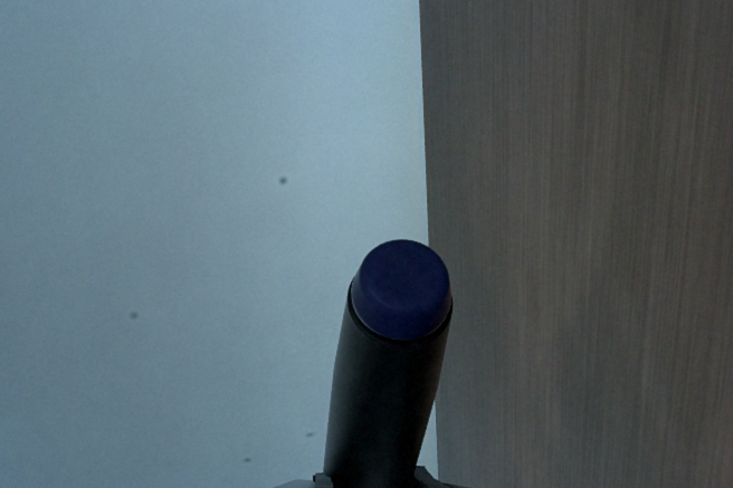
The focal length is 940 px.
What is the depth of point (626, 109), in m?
0.28
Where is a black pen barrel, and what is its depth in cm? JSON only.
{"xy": [377, 413], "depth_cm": 10.3}
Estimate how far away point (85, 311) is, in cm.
52.3
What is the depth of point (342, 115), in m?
0.50
